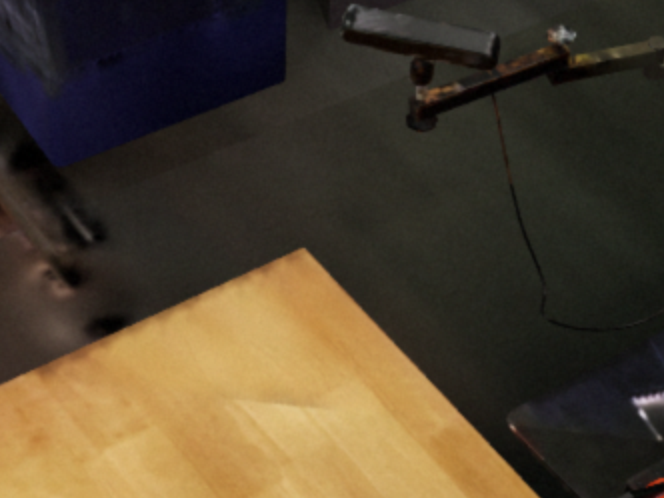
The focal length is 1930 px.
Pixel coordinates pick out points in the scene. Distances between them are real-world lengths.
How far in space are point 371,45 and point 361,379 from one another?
1.269 ft

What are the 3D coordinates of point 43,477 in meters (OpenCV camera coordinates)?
(-0.317, 0.250, 2.118)

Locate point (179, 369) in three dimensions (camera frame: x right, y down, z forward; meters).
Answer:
(-0.177, 0.139, 2.238)

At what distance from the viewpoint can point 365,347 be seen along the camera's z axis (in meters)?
2.272

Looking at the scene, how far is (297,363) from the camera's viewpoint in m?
2.250

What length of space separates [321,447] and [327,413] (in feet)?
0.166

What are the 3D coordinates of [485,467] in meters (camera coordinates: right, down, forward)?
(0.170, 0.243, 2.148)

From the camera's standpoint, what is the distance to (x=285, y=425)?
2182mm

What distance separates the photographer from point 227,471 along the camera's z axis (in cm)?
213.2

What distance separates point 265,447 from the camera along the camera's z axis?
2158 millimetres

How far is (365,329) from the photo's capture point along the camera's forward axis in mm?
2292

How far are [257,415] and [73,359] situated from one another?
23.0 centimetres

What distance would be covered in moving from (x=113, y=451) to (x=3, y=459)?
0.121 metres

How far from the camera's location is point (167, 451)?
2.150m

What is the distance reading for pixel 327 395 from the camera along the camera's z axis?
2216 mm

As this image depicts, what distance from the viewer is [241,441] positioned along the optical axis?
216.3cm
